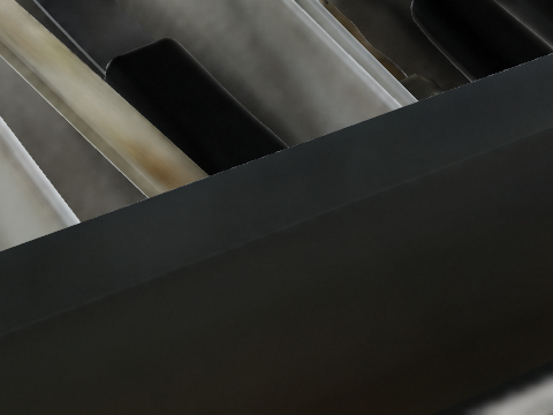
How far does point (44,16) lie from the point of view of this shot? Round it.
52 cm.

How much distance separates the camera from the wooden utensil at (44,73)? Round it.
44 cm.

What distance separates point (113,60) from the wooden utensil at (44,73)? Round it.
4 cm.

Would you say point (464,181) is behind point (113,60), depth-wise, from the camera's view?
No.

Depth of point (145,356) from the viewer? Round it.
29 cm.

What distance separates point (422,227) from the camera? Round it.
31 cm.

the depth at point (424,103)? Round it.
31 cm.

